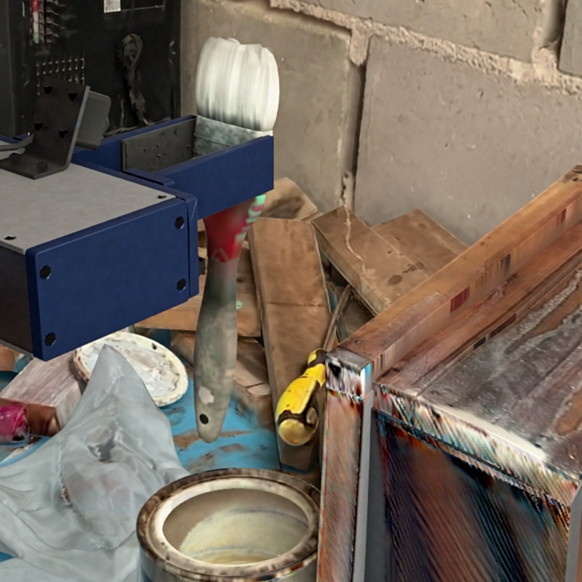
lens-to-paintbrush located at (x=225, y=225) distance = 68 centimetres
nearer to lens (point (x=484, y=370) / the pink small bottle located at (x=18, y=428)) = Point (x=484, y=370)
the white plastic bag located at (x=45, y=530) z-depth = 90 centimetres
camera-to-yellow screwdriver located at (x=304, y=418) distance = 97 centimetres
distant one of point (x=39, y=159), point (x=474, y=52) = Point (x=474, y=52)
point (x=39, y=159)–point (x=531, y=119) distance = 65 centimetres
larger camera distance point (x=506, y=10) or point (x=447, y=281) = Point (x=506, y=10)
